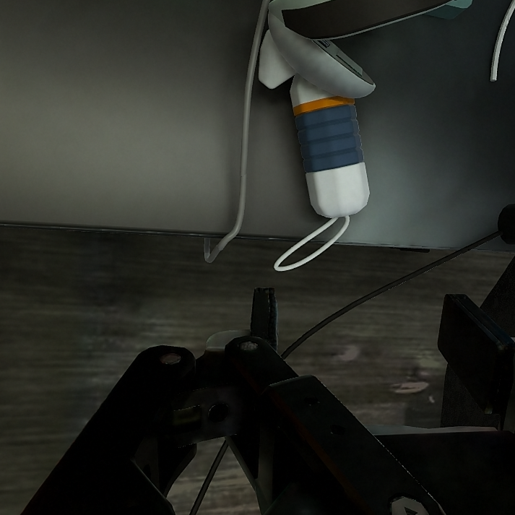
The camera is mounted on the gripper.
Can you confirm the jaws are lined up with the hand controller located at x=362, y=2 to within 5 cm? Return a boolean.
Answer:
False
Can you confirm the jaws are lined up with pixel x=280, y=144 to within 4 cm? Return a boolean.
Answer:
False
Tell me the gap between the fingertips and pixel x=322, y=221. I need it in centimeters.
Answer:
Approximately 12.2 cm
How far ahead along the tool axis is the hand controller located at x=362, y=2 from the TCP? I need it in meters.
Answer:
Approximately 0.063 m
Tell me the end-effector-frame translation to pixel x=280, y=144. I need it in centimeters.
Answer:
Left: 2.2 cm, up: 4.6 cm, forward: 12.6 cm
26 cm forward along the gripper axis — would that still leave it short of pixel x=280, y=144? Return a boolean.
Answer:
False
